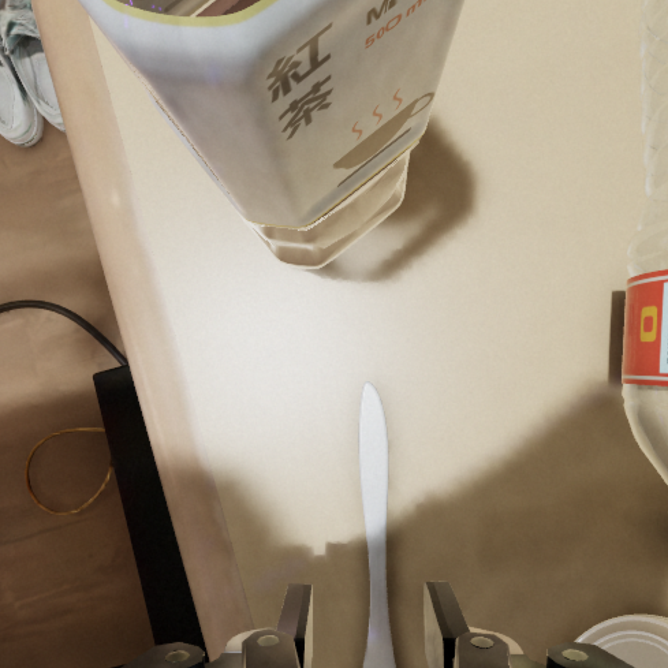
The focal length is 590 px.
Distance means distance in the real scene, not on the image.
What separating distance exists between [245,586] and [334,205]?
0.154 metres

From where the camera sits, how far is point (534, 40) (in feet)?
0.758

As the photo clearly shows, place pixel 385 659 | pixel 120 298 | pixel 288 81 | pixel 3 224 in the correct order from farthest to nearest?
pixel 3 224 > pixel 120 298 > pixel 385 659 > pixel 288 81

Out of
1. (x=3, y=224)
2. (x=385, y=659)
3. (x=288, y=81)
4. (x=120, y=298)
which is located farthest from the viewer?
(x=3, y=224)

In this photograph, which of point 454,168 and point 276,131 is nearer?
point 276,131

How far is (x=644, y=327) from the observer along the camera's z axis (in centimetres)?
18.5

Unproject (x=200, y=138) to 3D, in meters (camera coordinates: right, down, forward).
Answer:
(-0.021, -0.030, 0.095)

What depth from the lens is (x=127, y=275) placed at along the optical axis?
0.234 m

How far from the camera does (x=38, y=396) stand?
3.286ft

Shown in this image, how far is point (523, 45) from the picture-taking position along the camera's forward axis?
0.758ft

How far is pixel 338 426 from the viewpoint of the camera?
22.5cm

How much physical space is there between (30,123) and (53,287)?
0.263m

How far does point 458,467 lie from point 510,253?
0.085 m

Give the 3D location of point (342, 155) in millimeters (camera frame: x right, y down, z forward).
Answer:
(2, -37, 124)

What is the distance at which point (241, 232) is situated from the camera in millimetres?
231

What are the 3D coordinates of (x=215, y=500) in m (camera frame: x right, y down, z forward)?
(-0.046, 0.065, 0.225)

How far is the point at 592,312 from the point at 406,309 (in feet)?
0.235

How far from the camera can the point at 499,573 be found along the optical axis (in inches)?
8.64

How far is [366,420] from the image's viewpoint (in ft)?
0.726

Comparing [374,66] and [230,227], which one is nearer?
[374,66]

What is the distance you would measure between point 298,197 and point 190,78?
0.053 meters

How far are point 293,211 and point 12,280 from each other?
1.031m

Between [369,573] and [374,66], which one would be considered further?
[369,573]
